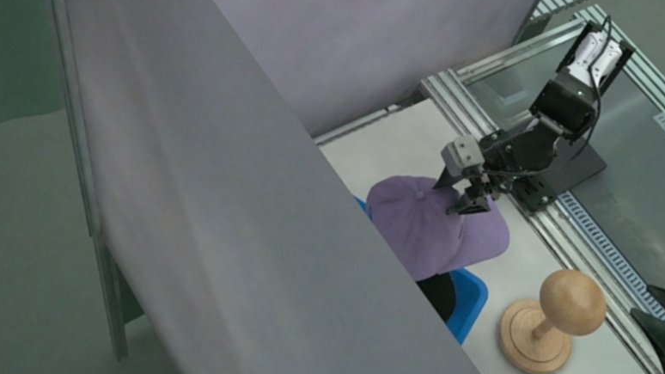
Which object lies further away from the lens, point (207, 16) or the wooden hat stand at (534, 326)?
[A] point (207, 16)
[B] the wooden hat stand at (534, 326)
Answer: B
whether point (302, 315) is farther from the viewer than point (575, 92)
[A] Yes
[B] No
Answer: B
How far off is point (448, 272) from whoever took this picture?
[A] 285 cm
[B] 601 cm
[C] 135 cm
[D] 64 cm
Answer: C
Measure the straight-line distance from point (448, 272) to the wooden hat stand at (534, 326).
[A] 86 cm
[B] 155 cm
[C] 47 cm
[D] 26 cm
Answer: D
How far is point (270, 140) from me, looking through this camera?
[A] 166 cm
[B] 99 cm
[C] 59 cm
Answer: C
How far are point (203, 363) and point (302, 315) from each other?
[A] 24 cm
[B] 36 cm
[C] 54 cm
Answer: C
Camera distance of point (203, 363)?
[A] 58 cm
[B] 14 cm
[C] 28 cm
[D] 119 cm
Answer: D
Calculate the distance from point (270, 140) to point (207, 16).
[A] 5 cm
[B] 2 cm
[C] 1 cm
[D] 11 cm
Answer: D
